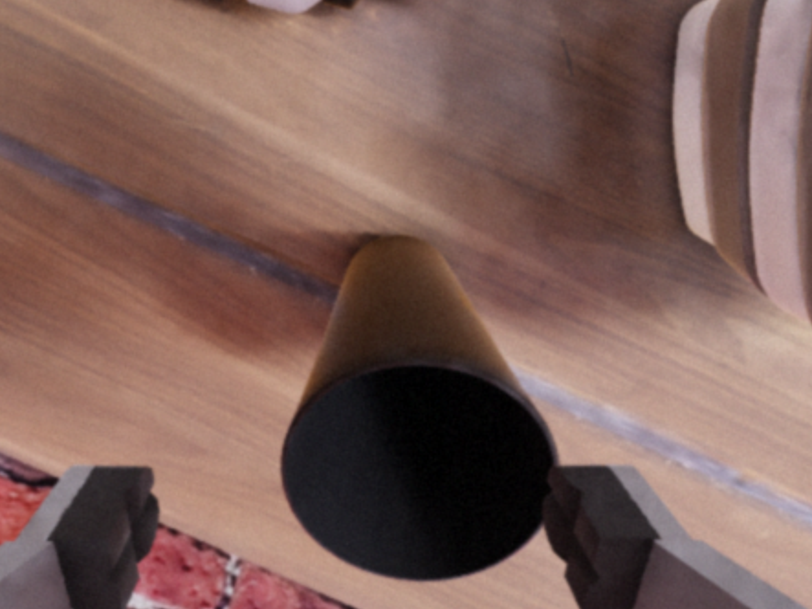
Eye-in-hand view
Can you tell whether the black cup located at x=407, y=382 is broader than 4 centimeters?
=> yes
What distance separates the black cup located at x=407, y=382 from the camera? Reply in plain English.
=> From the viewpoint of this photo, the black cup located at x=407, y=382 is 26.2 centimeters away.
